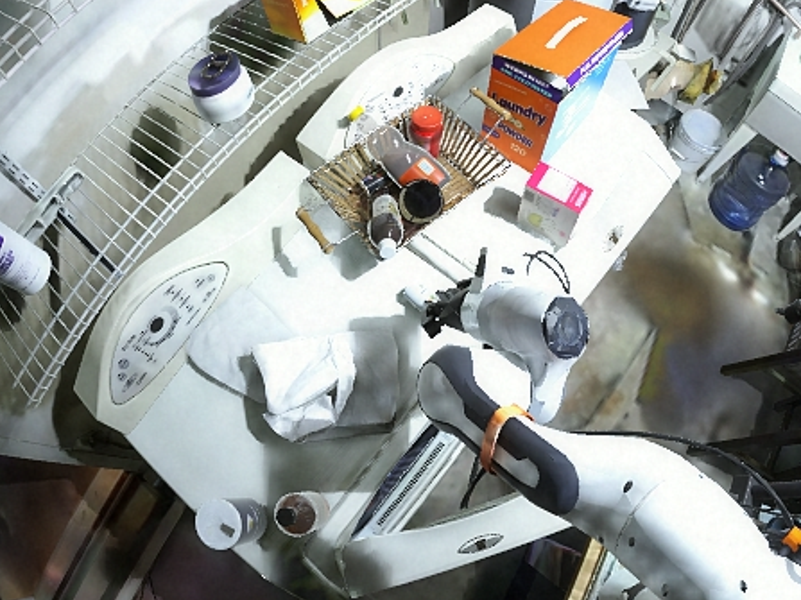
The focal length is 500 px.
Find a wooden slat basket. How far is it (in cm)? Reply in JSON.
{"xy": [454, 194], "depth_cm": 100.7}
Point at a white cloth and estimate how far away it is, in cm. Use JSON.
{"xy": [359, 389], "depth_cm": 89.7}
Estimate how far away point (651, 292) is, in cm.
202.5
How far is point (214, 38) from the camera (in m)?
0.804
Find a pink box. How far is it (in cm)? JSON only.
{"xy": [556, 197], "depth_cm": 88.3}
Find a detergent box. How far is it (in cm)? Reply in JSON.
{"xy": [567, 43], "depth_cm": 79.8}
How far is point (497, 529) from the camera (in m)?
0.922
